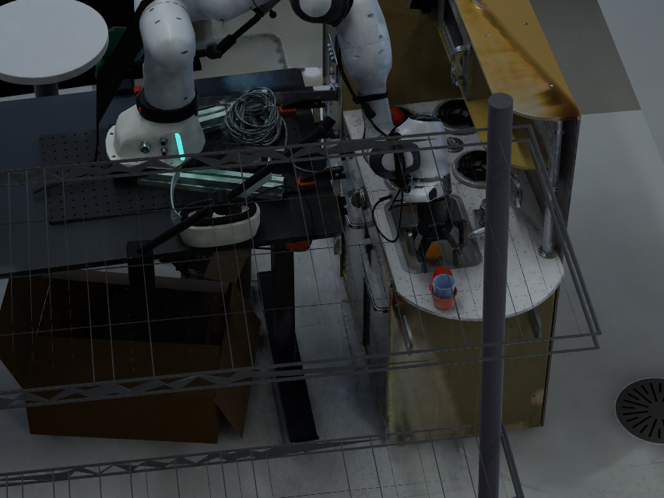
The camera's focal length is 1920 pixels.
From the surface at (470,380), how far is the surface at (571,421)? (Unit: feet) Answer in a sentence. -> I get 1.1 ft.
how far apart the surface at (79,64) and the grey cable at (264,99)
(Unit: feet) Answer in a sentence. -> That's roughly 1.7 ft.
The grey cable at (264,99) is how far from the camera? (Unit: feet) Tell me briefly. -> Roughly 14.6 ft.
From this vantage point, how far off is the surface at (571,421)? (Unit: feet) Answer in a sentence. -> The surface at (571,421) sits about 15.6 ft away.
i need the depth for the surface at (79,64)
(Unit: feet) Answer in a sentence. -> It's about 15.4 ft away.
Say which is nearer to the lens: the surface at (212,3) or the surface at (514,419). Tell me briefly. -> The surface at (212,3).
i need the depth for the surface at (404,317)
(Unit: feet) Answer in a sentence. -> I'd say 14.4 ft.
